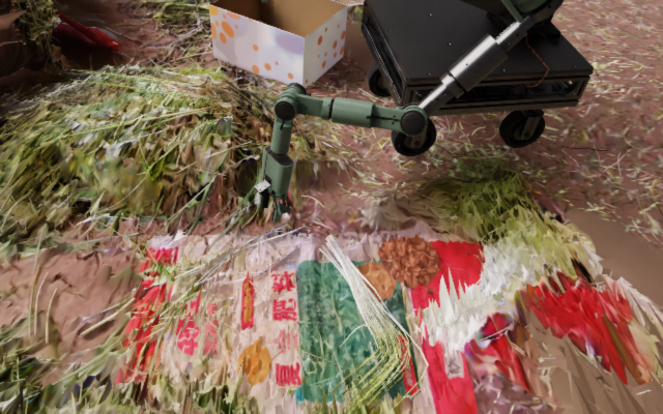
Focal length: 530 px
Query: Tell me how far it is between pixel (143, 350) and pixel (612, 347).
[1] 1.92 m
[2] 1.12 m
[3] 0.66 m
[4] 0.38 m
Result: 2
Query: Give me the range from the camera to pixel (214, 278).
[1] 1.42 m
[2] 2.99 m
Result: 1
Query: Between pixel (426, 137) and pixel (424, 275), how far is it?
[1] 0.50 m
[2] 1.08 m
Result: 1
